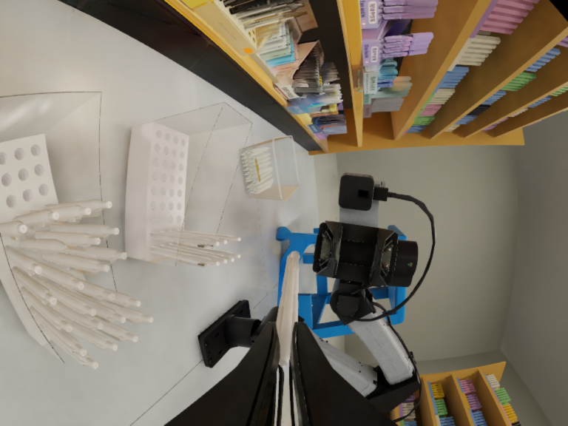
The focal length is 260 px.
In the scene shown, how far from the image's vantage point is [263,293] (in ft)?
2.42

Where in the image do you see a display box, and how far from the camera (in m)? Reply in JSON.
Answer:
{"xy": [168, 162], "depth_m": 0.268}

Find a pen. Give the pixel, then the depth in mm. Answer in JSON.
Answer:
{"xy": [290, 310], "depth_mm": 105}

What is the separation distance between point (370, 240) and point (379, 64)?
15.37 inches

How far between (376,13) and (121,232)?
49.9cm

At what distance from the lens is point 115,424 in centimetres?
20.8

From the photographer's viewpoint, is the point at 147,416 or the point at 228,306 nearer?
the point at 147,416

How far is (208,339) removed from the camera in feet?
1.38

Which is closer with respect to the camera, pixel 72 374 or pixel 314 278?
pixel 72 374

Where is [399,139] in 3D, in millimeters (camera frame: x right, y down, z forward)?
(674, -428, 1380)

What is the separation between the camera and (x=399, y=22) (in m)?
0.43

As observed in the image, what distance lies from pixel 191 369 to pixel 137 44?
0.55 m

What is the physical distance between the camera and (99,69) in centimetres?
24.1

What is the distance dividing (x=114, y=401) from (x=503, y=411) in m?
1.88

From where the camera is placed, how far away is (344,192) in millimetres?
312

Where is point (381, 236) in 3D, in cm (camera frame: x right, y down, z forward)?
(10.3, 2.5, 26.4)

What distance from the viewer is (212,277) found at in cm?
49.2

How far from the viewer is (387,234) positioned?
0.888 ft

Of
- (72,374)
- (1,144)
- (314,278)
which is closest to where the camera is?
(1,144)
